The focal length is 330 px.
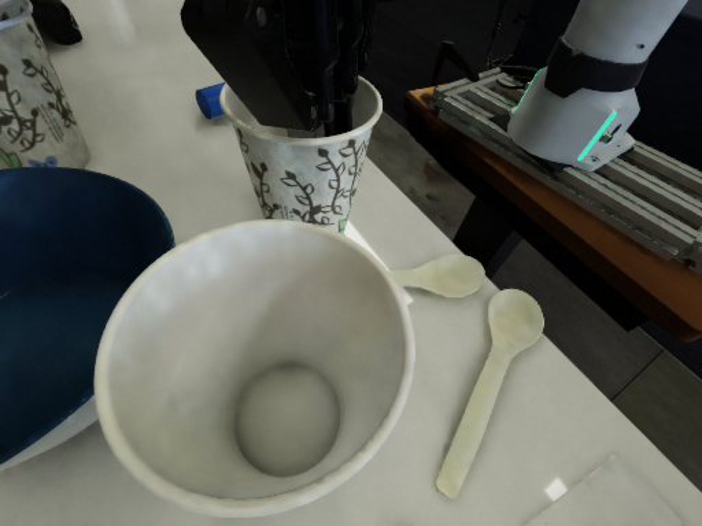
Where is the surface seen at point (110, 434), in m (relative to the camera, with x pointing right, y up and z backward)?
(-0.056, -0.040, -0.077)

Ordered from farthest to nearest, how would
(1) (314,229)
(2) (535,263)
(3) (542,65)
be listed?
(2) (535,263) → (3) (542,65) → (1) (314,229)

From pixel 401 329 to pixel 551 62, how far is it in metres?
0.56

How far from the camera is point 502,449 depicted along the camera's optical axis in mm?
189

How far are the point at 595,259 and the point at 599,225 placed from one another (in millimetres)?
65

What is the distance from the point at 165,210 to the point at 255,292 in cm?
18.1

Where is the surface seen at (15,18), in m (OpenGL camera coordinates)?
(-0.213, 0.156, -0.212)

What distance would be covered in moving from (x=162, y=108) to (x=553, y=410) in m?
0.46

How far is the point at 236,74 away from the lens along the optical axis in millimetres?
126

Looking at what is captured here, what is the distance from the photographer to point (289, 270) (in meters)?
0.14

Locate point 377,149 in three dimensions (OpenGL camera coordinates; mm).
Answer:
(150, 633, -1861)

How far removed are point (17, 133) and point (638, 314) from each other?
700 millimetres

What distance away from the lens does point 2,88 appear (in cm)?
22.3

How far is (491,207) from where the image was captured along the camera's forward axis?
0.62 m

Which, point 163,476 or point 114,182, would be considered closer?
point 163,476

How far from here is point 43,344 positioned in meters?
0.20

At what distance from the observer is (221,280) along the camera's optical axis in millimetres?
133

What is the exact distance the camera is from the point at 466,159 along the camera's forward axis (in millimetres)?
625

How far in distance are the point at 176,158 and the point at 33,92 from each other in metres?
0.10

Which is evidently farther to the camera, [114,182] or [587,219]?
[587,219]

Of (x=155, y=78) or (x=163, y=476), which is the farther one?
(x=155, y=78)

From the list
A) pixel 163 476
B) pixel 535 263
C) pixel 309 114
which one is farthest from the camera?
pixel 535 263

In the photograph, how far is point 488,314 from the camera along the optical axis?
23.9cm
